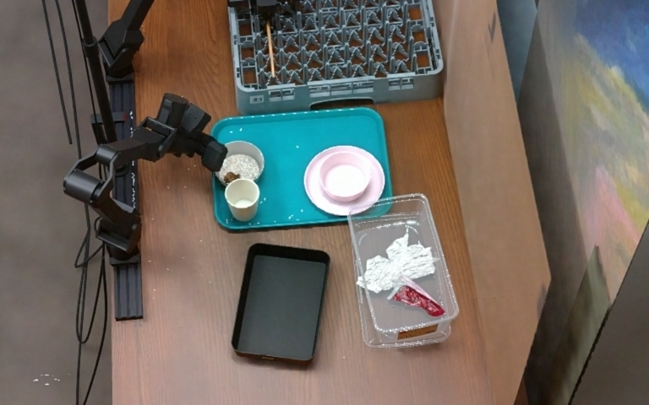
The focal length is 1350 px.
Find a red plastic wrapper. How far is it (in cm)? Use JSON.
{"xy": [405, 287], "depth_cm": 297.6}
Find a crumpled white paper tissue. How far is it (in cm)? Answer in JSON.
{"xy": [417, 261], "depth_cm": 300.2}
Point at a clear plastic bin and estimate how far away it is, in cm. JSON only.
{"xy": [385, 218], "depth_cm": 305.5}
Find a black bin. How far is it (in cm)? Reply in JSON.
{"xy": [287, 284], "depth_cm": 301.1}
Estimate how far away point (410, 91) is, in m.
3.213
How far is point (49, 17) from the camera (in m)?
4.312
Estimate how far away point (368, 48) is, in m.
3.238
